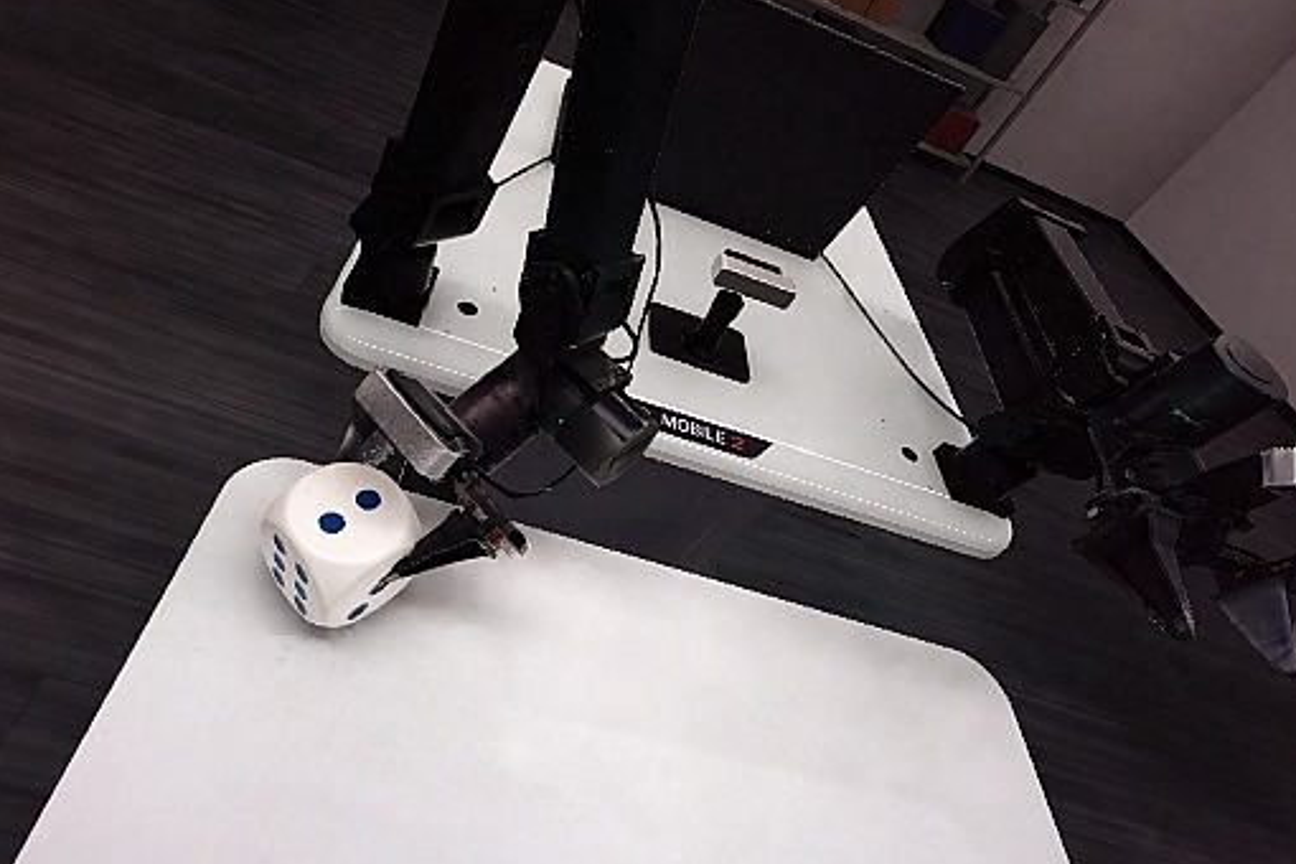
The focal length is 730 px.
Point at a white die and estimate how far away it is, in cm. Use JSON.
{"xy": [324, 567], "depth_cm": 44.5}
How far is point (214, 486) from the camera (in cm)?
130.0
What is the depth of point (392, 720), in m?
0.48
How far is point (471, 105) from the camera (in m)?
0.46
